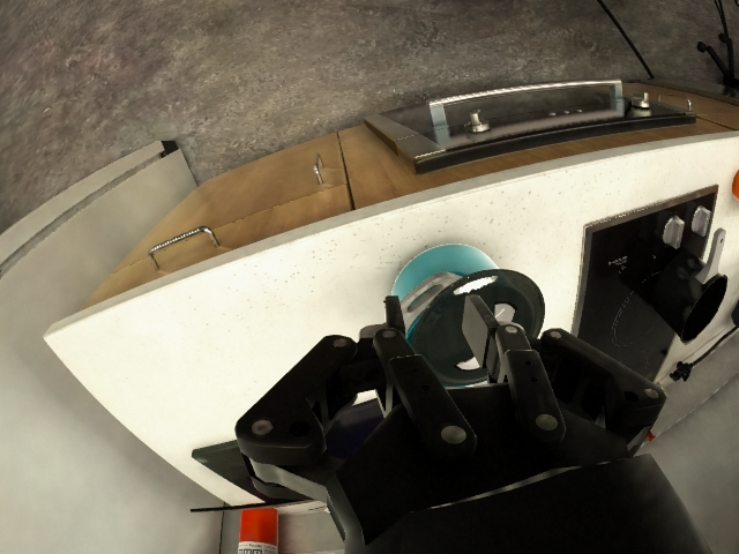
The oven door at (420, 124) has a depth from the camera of 56.6 centimeters.
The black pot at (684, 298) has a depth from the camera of 30.8 centimeters.
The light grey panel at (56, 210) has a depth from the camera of 42.2 centimeters.
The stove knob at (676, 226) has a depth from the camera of 30.2 centimeters.
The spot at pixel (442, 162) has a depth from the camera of 39.6 centimeters.
